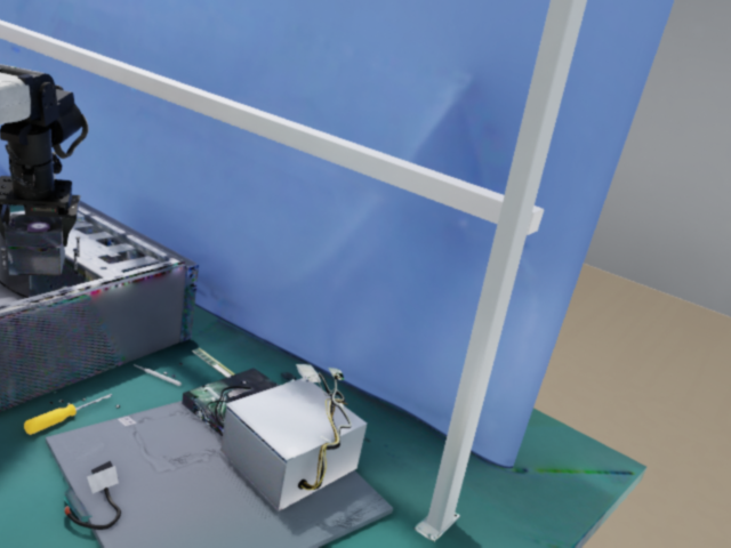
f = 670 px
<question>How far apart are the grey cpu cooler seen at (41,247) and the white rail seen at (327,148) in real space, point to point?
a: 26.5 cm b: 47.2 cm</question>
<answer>b</answer>
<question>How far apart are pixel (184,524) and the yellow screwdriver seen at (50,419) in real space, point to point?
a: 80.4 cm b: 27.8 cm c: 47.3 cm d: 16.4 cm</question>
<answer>b</answer>
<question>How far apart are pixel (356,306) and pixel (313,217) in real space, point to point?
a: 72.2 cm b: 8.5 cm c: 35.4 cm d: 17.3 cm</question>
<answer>d</answer>
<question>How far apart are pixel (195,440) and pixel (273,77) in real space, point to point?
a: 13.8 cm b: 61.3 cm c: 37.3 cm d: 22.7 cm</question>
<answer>b</answer>
